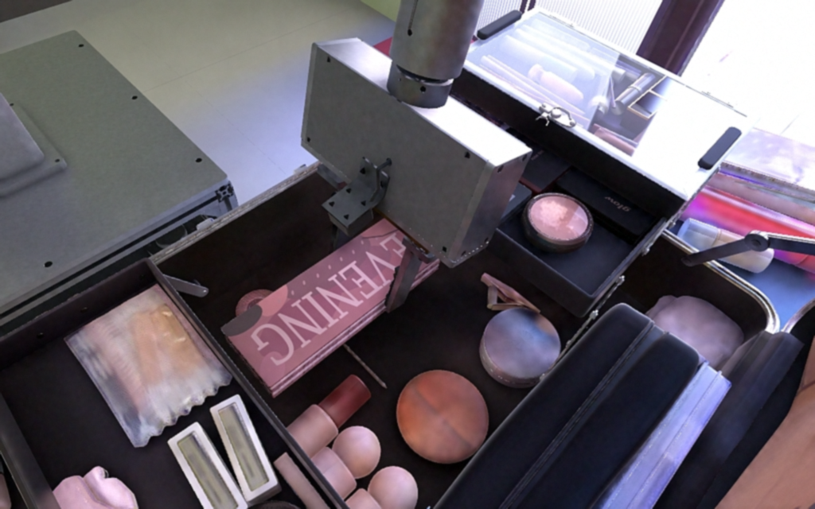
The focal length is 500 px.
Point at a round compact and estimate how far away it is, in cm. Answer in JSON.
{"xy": [509, 339], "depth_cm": 46.7}
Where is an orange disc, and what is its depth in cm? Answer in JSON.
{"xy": [447, 417], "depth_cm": 42.8}
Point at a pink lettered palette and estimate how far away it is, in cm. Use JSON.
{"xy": [286, 319], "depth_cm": 39.9}
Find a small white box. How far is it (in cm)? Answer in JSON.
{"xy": [198, 446], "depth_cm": 31.1}
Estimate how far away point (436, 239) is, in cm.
33.6
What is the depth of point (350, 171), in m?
0.371
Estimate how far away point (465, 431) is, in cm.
42.4
